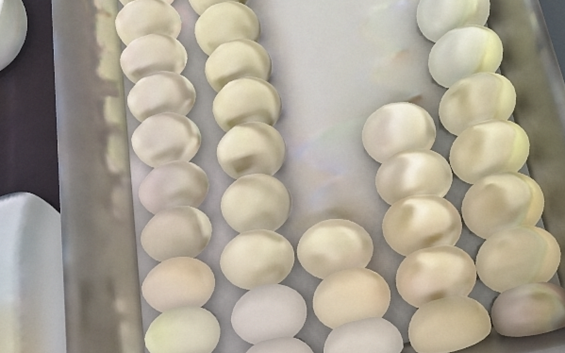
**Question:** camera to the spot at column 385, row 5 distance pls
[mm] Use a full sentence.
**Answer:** The spot at column 385, row 5 lies at roughly 454 mm from the camera.

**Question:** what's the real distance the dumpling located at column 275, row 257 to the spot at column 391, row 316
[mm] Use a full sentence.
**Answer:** Taking depth into account, the dumpling located at column 275, row 257 and the spot at column 391, row 316 are 82 mm apart.

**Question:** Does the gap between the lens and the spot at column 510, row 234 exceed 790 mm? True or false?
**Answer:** False

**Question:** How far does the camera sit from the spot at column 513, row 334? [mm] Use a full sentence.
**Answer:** The spot at column 513, row 334 is at a depth of 329 mm.

